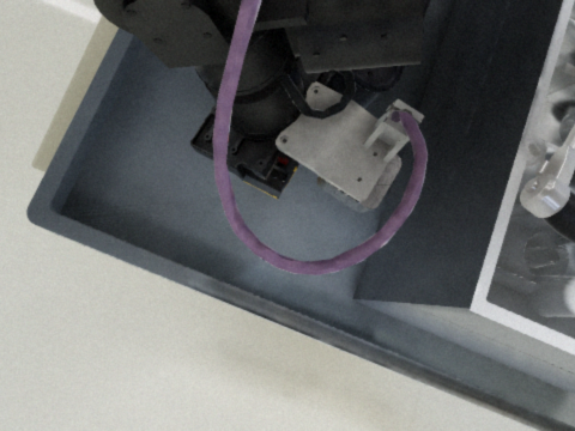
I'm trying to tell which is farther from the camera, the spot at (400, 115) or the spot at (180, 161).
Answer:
The spot at (180, 161).
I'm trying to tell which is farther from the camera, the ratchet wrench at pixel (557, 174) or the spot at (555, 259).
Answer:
The spot at (555, 259).
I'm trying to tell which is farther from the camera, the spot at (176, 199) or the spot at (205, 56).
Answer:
The spot at (176, 199).
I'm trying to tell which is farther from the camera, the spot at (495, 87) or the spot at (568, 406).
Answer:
The spot at (568, 406).
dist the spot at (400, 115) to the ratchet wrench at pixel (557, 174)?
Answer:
8.7 cm.
